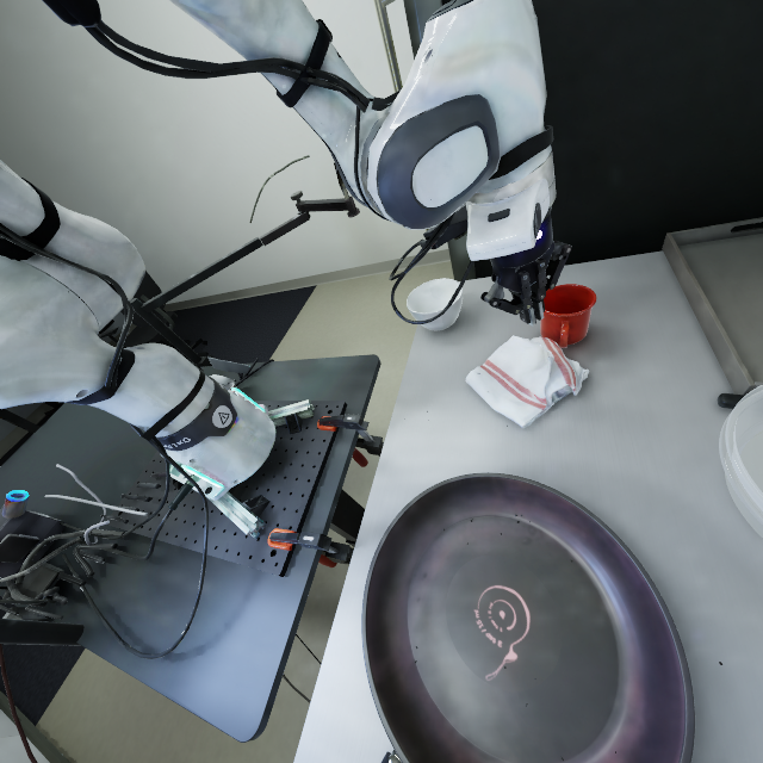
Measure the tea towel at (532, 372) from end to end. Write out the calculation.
Actual span ~ 16.0 cm
Edges: (496, 410), (559, 346)
Span in the image = sqrt((559 - 496)**2 + (410 - 346)**2) = 90 px
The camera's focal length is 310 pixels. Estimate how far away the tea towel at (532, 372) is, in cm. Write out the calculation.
Depth = focal length * actual span / span in the image = 310 * 16.0 / 90 = 55.1 cm
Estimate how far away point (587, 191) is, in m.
0.68
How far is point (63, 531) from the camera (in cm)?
67.7
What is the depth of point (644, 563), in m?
0.36
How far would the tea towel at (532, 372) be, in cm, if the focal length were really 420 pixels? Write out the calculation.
Depth = focal length * actual span / span in the image = 420 * 16.0 / 90 = 74.7 cm
